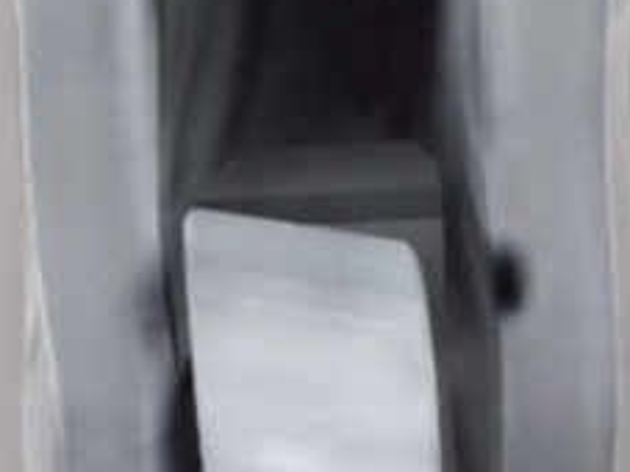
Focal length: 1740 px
As far as I can tell, the point at (228, 51) is 19.3 centimeters from the camera.
As far as I can tell, the point at (475, 65) is 16.3 centimeters from the camera.
As far as I can tell, the point at (362, 295) is 15.8 centimeters from the camera.
As far as I can tell, the point at (134, 65) is 16.0 centimeters from the camera.
As far as I can tell, the point at (245, 84) is 21.1 centimeters from the camera.
